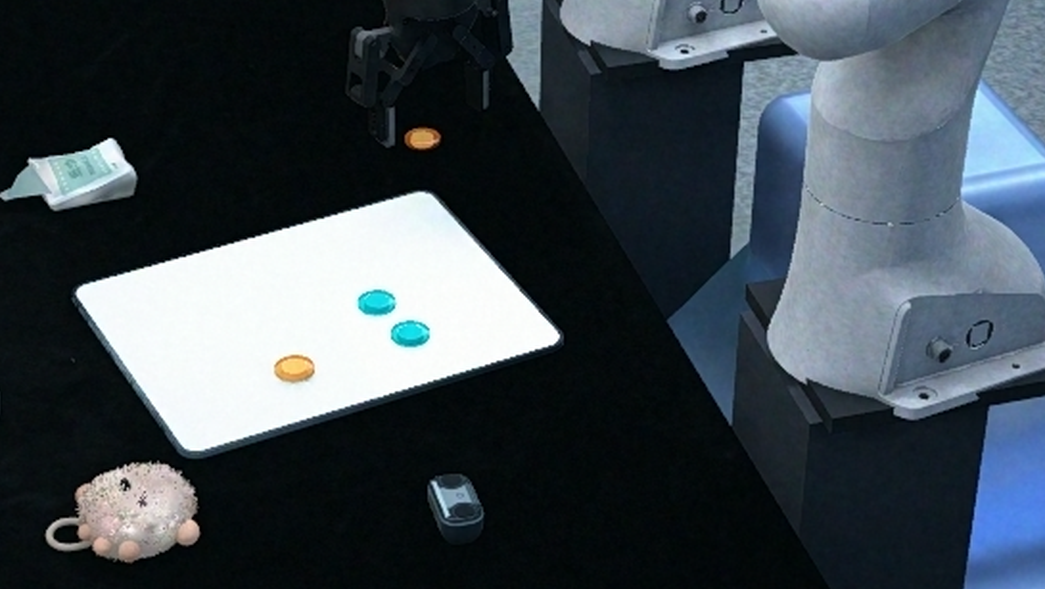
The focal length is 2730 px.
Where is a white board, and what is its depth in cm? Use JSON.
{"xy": [263, 313], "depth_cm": 201.2}
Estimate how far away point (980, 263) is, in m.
1.92
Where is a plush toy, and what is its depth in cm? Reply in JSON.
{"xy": [117, 524], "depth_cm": 177.2}
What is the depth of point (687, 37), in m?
2.34
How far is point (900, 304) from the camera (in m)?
1.89
